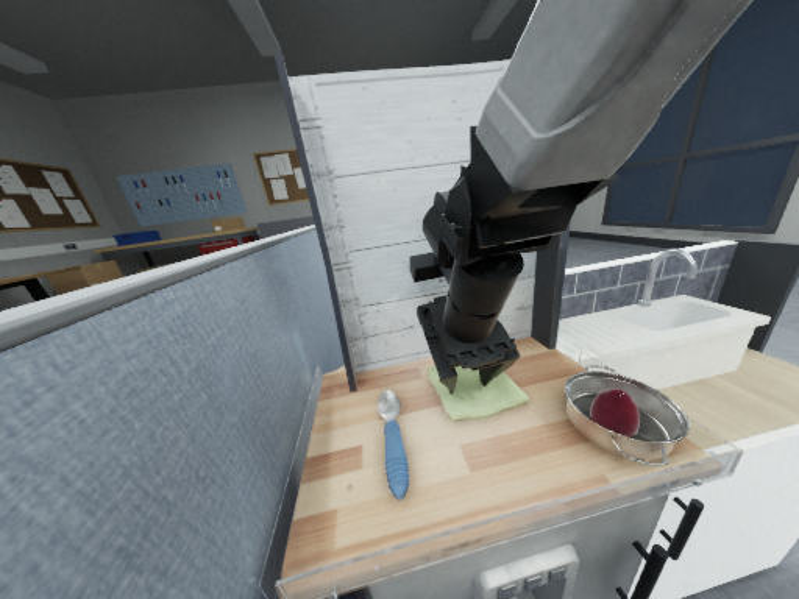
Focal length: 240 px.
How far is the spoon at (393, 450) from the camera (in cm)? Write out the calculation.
True size ≈ 13.8 cm
Edge pixels: (386, 390), (400, 500)
Size in the image = √((400 - 386)² + (500 - 390)²) = 111 px
Distance from the camera = focal length × true size / size in the image = 240 × 13.8 / 111 = 29.8 cm
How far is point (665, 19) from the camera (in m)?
0.073
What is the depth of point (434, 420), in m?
0.308
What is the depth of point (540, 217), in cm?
16.0
